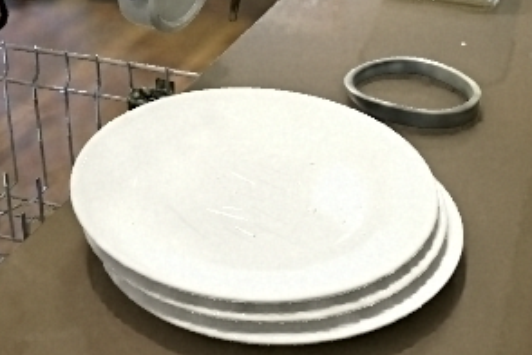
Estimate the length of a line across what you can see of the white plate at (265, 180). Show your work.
True size ~ 19.6 cm
Edge pixels: (70, 196), (437, 196)
Apparent size = 437 - 70 = 367 px
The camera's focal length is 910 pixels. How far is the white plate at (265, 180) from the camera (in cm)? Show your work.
Depth = focal length * true size / apparent size = 910 * 19.6 / 367 = 48.6 cm
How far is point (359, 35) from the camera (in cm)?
79.4
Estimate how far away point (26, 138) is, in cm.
235.5
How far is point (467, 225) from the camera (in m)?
0.544
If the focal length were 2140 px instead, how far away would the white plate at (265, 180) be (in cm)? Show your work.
Depth = focal length * true size / apparent size = 2140 * 19.6 / 367 = 114.3 cm
